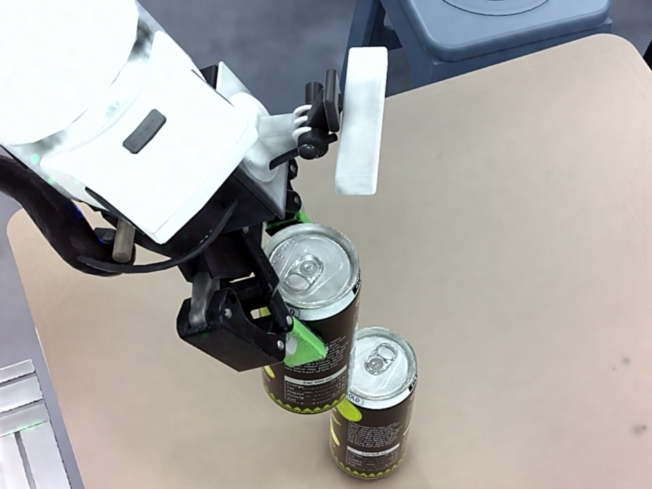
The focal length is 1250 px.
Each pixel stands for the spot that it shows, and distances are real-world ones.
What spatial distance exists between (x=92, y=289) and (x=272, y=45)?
1.415m

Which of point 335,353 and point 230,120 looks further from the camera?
point 335,353

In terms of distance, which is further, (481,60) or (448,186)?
(481,60)

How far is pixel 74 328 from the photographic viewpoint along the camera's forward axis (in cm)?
99.4

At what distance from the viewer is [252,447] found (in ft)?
3.084

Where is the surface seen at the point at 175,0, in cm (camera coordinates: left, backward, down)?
(29.2, -242.5, -47.2)

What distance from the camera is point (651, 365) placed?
0.981 m

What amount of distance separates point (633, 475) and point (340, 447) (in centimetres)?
22.2

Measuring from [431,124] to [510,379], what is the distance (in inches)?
10.11

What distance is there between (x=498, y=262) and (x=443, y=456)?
7.11 inches

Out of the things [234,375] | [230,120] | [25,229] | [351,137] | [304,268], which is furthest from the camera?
[25,229]

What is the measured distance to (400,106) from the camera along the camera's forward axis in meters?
1.122

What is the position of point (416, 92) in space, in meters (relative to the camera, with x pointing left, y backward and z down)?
(-0.081, -1.131, -0.138)

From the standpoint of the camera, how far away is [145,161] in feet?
1.689

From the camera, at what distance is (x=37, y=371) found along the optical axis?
6.507 feet

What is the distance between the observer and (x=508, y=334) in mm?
995

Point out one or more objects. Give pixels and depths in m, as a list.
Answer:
- black can (386, 409): 0.823 m

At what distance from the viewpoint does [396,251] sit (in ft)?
3.403
